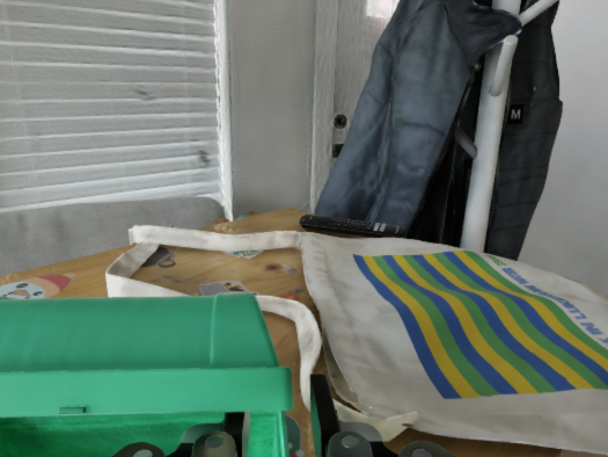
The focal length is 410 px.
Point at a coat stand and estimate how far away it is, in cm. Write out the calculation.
Location: (481, 162)
Edge pixels: (455, 136), (498, 144)
Apparent span = √((498 − 455)² + (144 − 136)²) = 44 px
True span ≈ 7.0 cm
Depth = focal length × true span ÷ apparent span = 410 × 7.0 ÷ 44 = 65.2 cm
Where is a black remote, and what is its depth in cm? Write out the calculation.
Location: (337, 223)
Edge pixels: (300, 221), (405, 233)
Apparent span = √((405 − 300)² + (233 − 221)²) = 106 px
True span ≈ 15.4 cm
Depth = focal length × true span ÷ apparent span = 410 × 15.4 ÷ 106 = 59.6 cm
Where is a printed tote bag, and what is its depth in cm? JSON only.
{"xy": [526, 374], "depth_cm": 30.1}
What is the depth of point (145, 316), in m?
0.144
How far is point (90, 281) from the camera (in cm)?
46.1
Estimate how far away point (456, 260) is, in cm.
50.3
